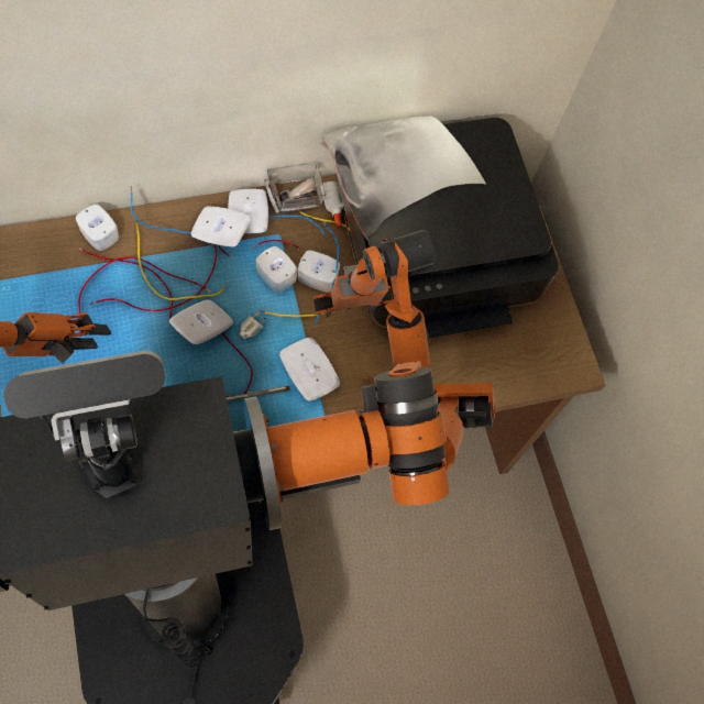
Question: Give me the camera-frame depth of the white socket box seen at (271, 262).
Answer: Approximately 1.90 m.

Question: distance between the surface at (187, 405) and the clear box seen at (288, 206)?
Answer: It comes to 0.98 m.

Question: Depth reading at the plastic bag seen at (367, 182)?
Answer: Roughly 1.84 m from the viewpoint.

